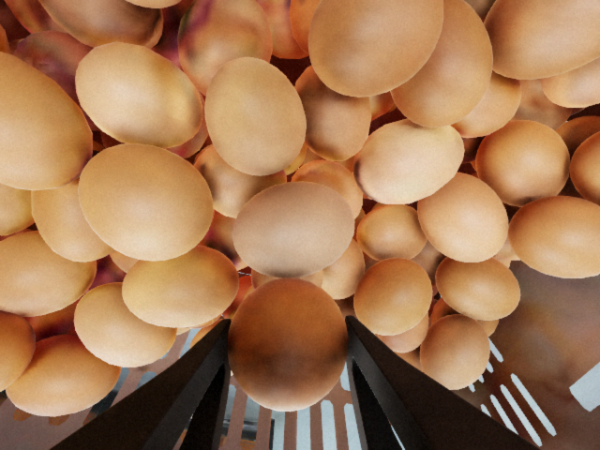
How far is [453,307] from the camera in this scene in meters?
0.195

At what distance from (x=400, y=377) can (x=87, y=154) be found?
13.0 cm

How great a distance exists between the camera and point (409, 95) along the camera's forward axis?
0.118m

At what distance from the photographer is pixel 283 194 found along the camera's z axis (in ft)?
0.373

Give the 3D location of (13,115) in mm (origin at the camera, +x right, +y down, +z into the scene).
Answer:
(-89, -34, 91)

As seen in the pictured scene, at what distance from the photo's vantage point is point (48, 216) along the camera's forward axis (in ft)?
0.417

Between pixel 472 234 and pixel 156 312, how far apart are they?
0.517 ft

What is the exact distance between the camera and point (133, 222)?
0.095 metres

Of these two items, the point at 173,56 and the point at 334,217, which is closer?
the point at 334,217

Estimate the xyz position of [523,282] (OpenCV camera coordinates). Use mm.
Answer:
(164, 42, 215)

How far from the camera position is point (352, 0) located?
8.0cm

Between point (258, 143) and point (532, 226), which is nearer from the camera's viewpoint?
point (258, 143)

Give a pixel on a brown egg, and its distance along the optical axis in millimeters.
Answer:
(294, 353), 79 millimeters

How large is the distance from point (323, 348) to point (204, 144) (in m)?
0.150

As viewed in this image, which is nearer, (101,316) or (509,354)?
(101,316)

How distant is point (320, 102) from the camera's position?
115mm

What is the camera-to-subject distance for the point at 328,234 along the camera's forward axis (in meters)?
0.113

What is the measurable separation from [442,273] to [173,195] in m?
0.172
